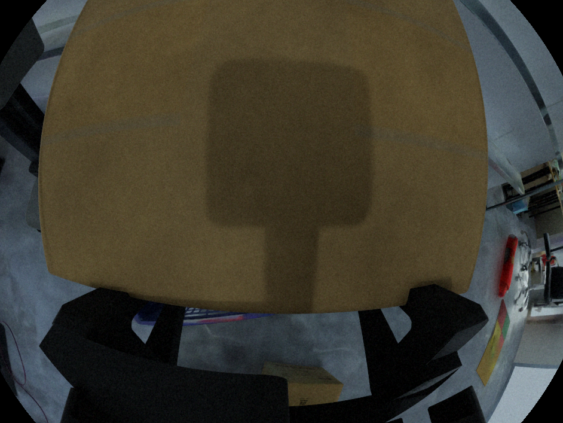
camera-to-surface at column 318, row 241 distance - 2.3 inches.
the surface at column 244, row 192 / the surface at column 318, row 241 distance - 0.9 inches.
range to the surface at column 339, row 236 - 2.3 inches.
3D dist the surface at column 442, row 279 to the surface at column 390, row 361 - 1.5 inches.
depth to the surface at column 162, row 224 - 2.1 inches.
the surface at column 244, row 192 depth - 2.1 inches.
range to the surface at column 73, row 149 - 1.9 inches.
